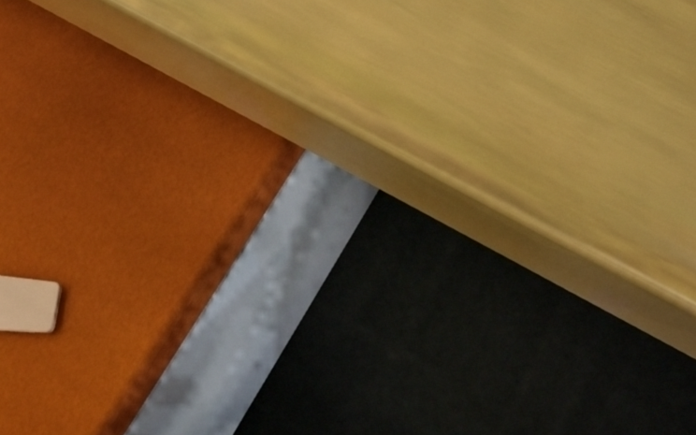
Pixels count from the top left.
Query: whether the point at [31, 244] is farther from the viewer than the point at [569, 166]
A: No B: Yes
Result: B
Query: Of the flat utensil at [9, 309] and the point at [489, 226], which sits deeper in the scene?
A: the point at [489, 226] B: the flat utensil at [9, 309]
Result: B
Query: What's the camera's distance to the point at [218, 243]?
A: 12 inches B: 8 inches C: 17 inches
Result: A
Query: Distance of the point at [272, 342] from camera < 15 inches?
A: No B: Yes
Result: A
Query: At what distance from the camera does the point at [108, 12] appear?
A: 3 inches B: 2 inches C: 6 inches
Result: C
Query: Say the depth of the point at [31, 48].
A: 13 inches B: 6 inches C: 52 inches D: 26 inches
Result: A
